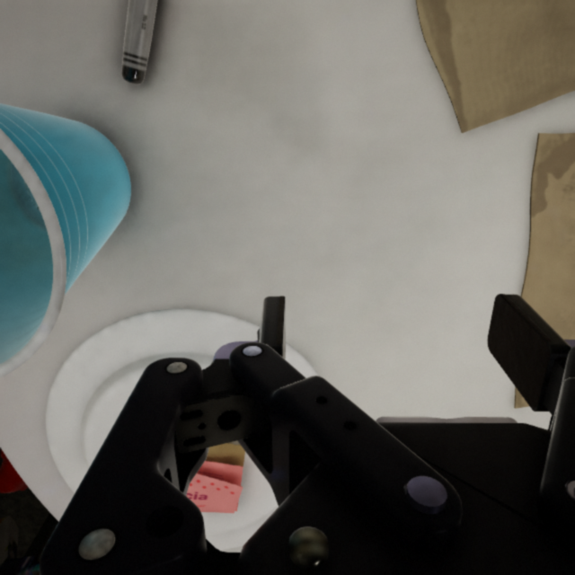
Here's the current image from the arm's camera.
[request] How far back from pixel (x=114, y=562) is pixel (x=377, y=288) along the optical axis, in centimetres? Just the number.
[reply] 19.5
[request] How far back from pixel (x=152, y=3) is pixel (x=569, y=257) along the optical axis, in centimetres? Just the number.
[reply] 4.5
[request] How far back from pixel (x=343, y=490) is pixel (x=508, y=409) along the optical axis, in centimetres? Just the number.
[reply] 20.9
